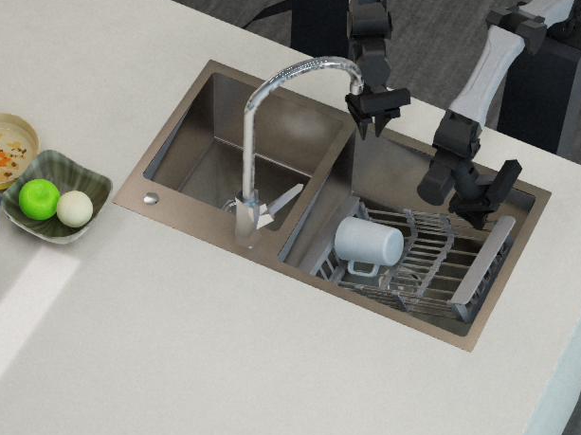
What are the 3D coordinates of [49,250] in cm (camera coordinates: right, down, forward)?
(-45.3, 6.2, 340.2)

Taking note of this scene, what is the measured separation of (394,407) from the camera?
3.222m

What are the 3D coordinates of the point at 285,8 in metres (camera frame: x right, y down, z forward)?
(-0.013, -0.564, 4.879)

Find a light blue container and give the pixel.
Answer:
(354,239)

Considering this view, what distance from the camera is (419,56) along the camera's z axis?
4794mm

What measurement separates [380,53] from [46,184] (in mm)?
673

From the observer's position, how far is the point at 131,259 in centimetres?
339.6

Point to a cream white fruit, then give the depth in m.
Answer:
(75, 201), 3.375 m

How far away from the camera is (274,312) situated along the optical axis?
3.335 m

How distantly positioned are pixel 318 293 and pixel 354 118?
37.1 cm

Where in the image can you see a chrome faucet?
(247, 227)

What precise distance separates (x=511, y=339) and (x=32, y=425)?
0.878 m

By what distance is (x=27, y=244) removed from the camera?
3.410 metres

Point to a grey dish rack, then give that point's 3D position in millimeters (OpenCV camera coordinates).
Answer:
[487,252], at (369, 66, 3400)

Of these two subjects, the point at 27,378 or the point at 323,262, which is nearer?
the point at 27,378

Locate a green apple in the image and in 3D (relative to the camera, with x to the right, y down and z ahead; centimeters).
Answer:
(39,204), at (-47.0, -2.5, 338.6)

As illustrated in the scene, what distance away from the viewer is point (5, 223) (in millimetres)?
3437

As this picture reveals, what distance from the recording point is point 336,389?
3.240m

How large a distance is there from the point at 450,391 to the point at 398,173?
57.6 cm

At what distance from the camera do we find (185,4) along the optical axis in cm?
488.0

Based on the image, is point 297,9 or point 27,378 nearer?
point 27,378

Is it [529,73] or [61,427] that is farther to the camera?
[529,73]
